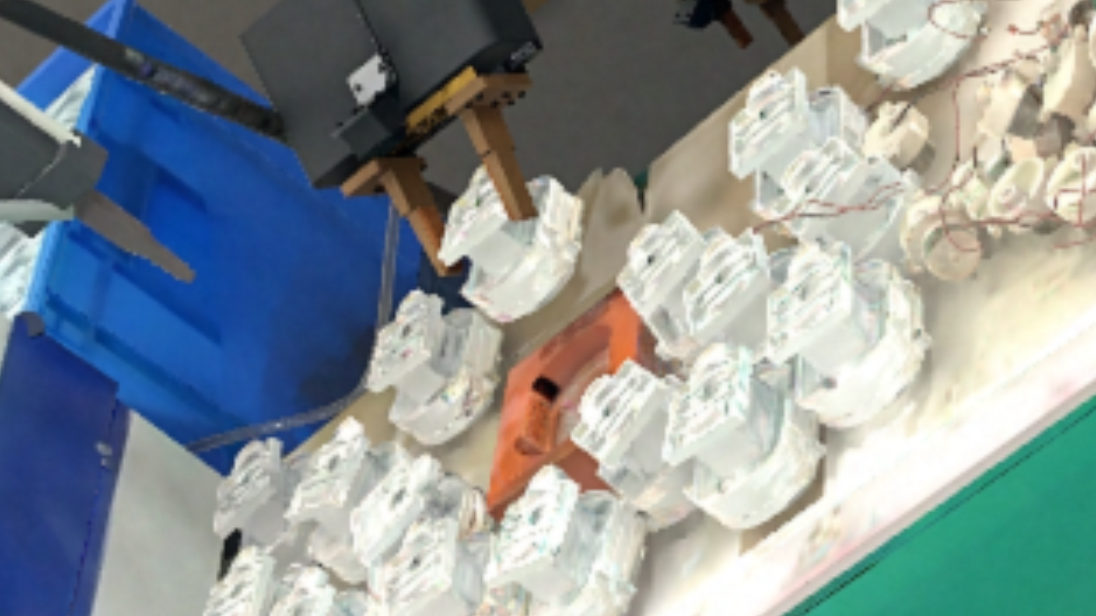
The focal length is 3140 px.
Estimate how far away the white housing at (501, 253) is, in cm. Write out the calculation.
Actual size ≈ 7.2 cm
Opposite edges: (469, 300), (555, 178)
Size in the image = √((555 − 469)² + (300 − 178)²) = 149 px
Distance from the camera = focal length × actual size ÷ size in the image = 3140 × 7.2 ÷ 149 = 151.7 cm
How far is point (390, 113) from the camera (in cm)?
149.2
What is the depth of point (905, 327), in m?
1.316
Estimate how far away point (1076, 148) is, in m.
1.296
